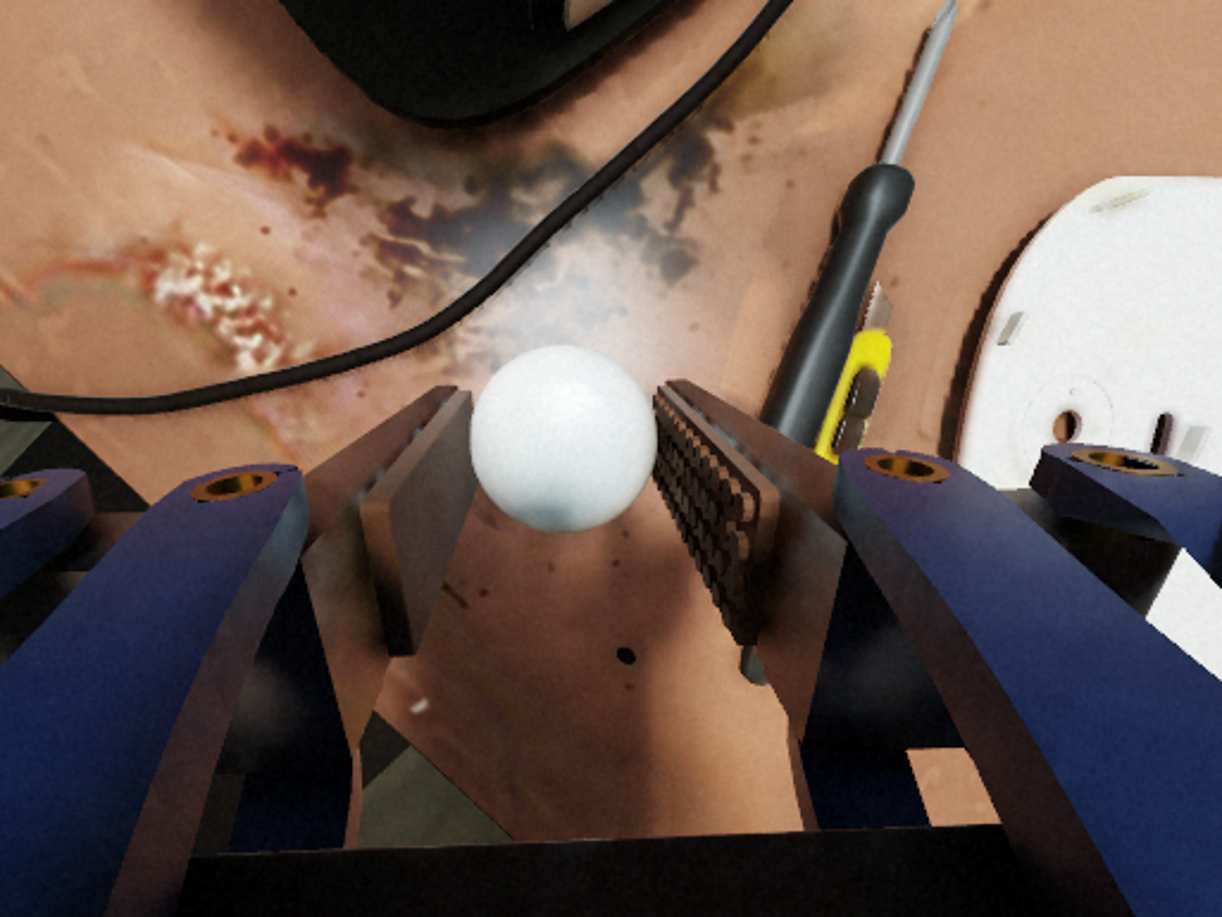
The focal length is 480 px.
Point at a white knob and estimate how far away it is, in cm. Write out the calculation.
Location: (594, 453)
Edge pixels: (469, 439), (656, 439)
Size in pixels = 656 − 469 = 187 px
Real size ≈ 3.6 cm
Distance from the camera = focal length × real size ÷ size in pixels = 480 × 3.6 ÷ 187 = 9.2 cm
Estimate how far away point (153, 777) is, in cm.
1.6
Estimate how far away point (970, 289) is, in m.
0.18
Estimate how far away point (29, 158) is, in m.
0.17
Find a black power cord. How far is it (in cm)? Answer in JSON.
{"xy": [549, 225], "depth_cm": 17.0}
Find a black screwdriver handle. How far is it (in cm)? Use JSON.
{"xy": [827, 353], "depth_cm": 16.4}
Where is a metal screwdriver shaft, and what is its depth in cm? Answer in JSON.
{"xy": [951, 8], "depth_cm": 16.1}
